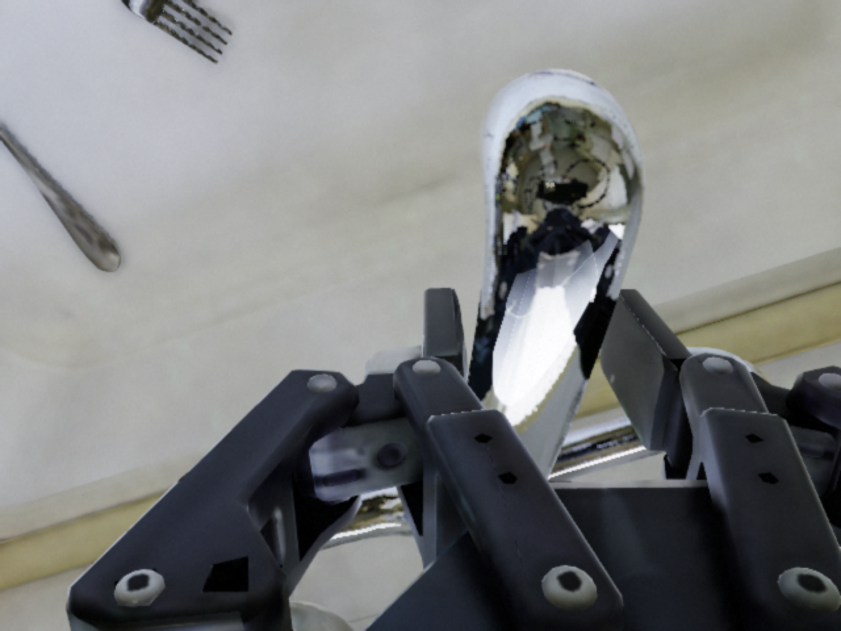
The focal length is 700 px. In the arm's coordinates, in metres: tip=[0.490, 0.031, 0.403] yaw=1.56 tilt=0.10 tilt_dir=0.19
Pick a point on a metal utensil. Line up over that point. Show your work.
Metal utensil: pixel (80, 226)
Spot straight below the gripper: (439, 65)
Offset right in the image: about -0.255 m
Offset up in the image: about -0.111 m
Image right, in the arm's axes = (cos(yaw), sin(yaw)) = (cos(1.56), sin(1.56)) = (0.011, 1.000)
Image up, in the arm's axes = (-sin(yaw), cos(yaw)) = (-1.000, 0.011)
Move = offset right * image right + offset up * image up = -0.255 * (0.011, 1.000) + (-0.111) * (-1.000, 0.011) = (0.108, -0.256) m
New position = tip + move = (0.490, 0.031) + (0.108, -0.256) = (0.598, -0.225) m
Distance to move = sqrt(0.108^2 + (-0.256)^2) = 0.278 m
Lined up already (within 0.02 m)? 0.278 >= 0.02, so no
